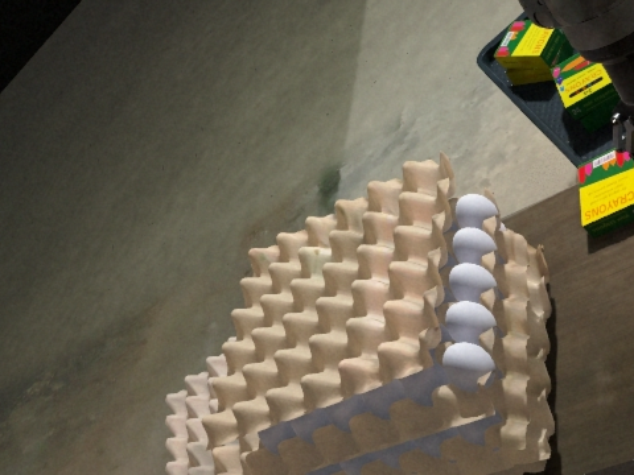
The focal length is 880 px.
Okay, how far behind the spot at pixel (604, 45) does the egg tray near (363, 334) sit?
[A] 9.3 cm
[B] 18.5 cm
B
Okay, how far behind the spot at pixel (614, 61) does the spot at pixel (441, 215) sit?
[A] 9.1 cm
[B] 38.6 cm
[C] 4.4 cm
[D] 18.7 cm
D
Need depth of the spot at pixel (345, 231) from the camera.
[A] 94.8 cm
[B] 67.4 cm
A
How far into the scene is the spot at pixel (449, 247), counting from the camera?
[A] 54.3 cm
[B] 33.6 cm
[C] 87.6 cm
C
